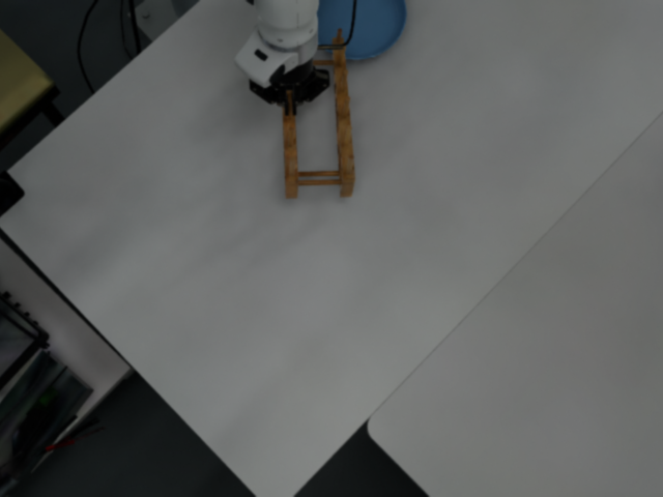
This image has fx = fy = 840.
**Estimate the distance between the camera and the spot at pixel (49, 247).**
1.53 meters

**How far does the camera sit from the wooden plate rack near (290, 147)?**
1.44 meters

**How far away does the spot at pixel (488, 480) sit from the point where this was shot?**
1.46 meters

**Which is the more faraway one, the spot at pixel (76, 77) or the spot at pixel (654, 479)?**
the spot at pixel (76, 77)

